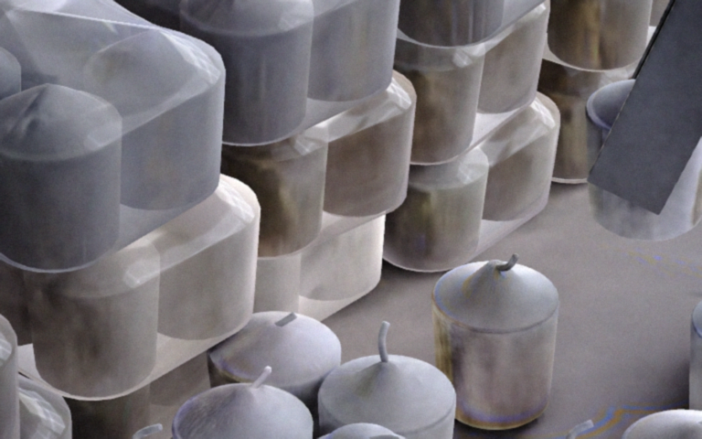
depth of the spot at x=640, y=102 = 69.0 cm
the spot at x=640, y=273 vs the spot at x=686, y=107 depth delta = 12.2 cm
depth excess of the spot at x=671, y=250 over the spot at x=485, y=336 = 10.9 cm
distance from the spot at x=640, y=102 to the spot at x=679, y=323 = 11.7 cm
